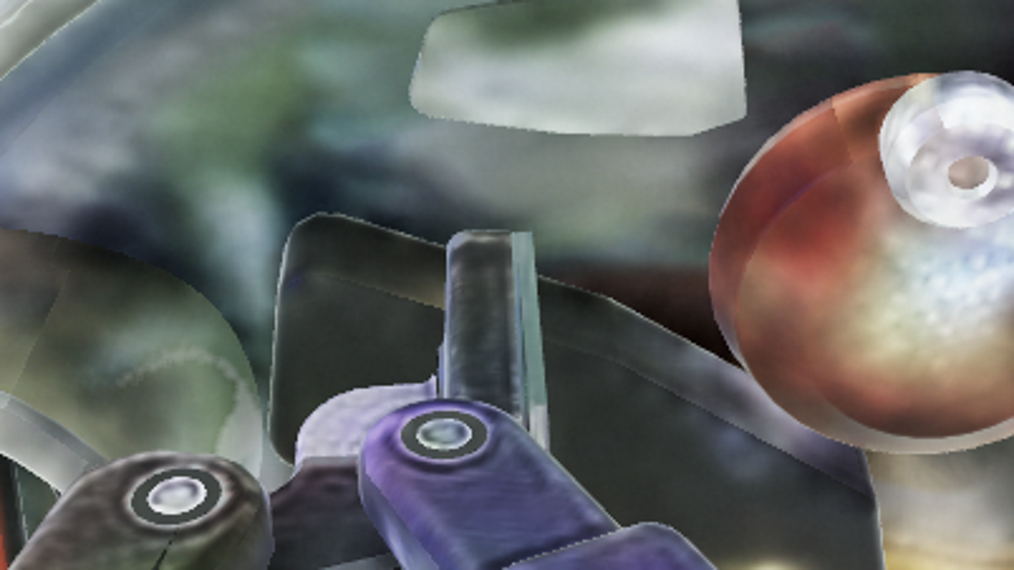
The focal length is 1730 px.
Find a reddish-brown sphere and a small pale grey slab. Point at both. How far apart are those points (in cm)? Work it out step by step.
Reddish-brown sphere: pixel (868, 250), depth ≈ 17.4 cm
Small pale grey slab: pixel (689, 79), depth ≈ 19.1 cm
Gap across the image ≈ 2.4 cm
Depth gap = 19.1 - 17.4 = 1.7 cm
Straight-line distance = √(gap across the image² + depth gap²) = √(2.4² + 1.7²) = 2.9 cm
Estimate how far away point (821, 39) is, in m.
0.189
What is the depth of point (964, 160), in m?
0.165
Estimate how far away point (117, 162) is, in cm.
19.4
